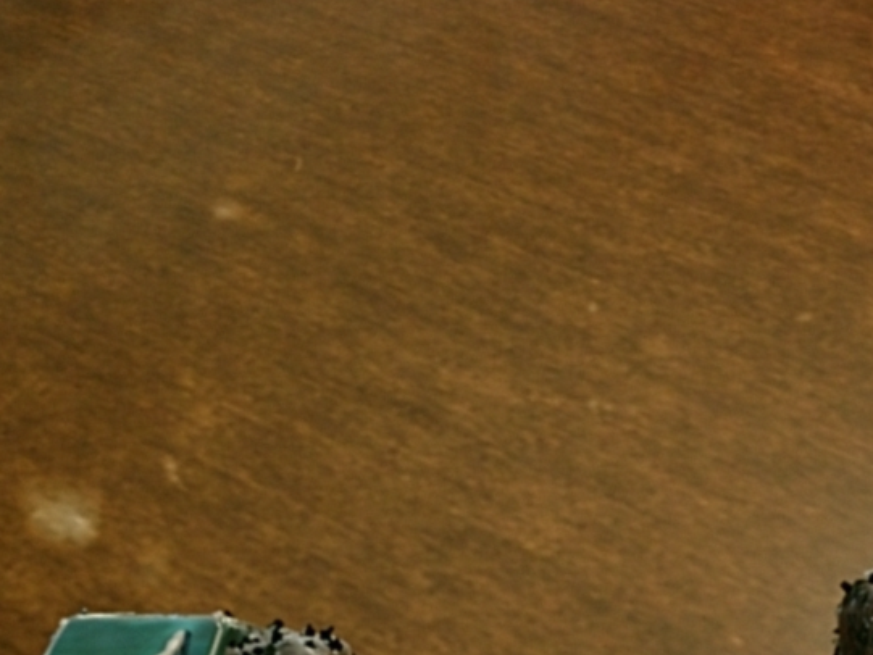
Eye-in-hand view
Tell me how far the end effector's fingertips are from the spot at (378, 218). Answer in m. Just the number. 0.242
